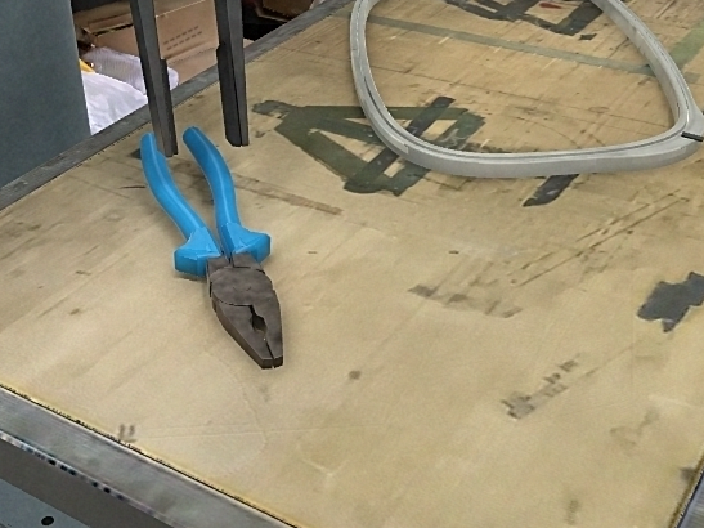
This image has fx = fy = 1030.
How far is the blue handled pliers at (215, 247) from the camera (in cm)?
54.7
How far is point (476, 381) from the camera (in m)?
0.459
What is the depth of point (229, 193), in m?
0.575
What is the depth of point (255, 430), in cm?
44.0
